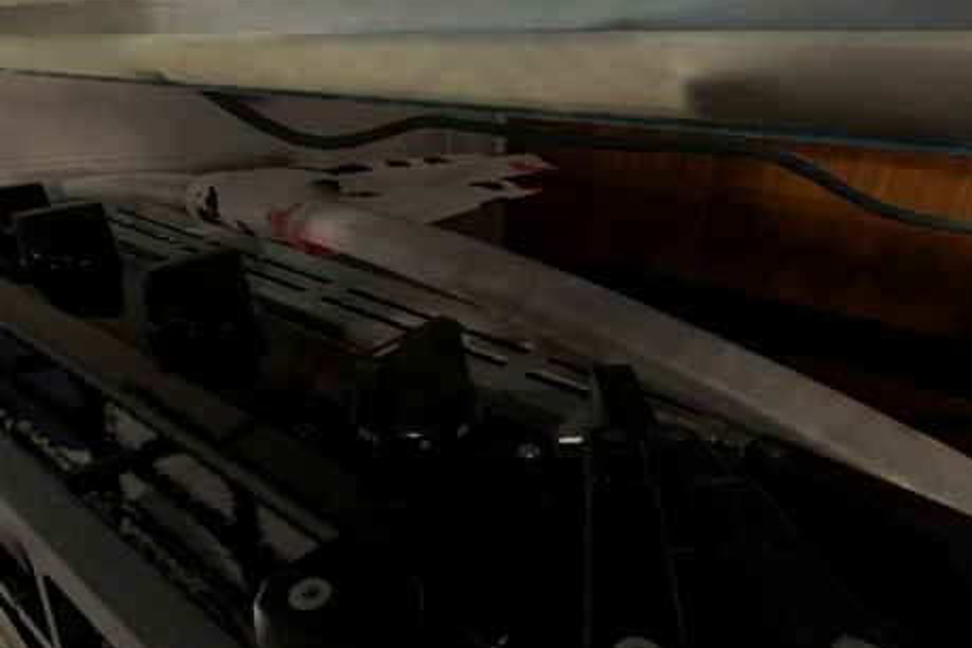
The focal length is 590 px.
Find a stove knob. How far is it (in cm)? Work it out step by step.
Position in the image: (208, 286)
Edge pixels: (184, 254), (209, 346)
Span in pixels = √((209 - 184)² + (346 - 254)²) = 95 px
Real span ≈ 4.9 cm
Depth = focal length · real span / span in pixels = 590 · 4.9 / 95 = 30.4 cm
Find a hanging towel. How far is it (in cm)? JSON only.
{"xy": [369, 185], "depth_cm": 38.0}
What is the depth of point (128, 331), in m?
0.31
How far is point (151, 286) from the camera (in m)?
0.28
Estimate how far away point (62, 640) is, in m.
0.21
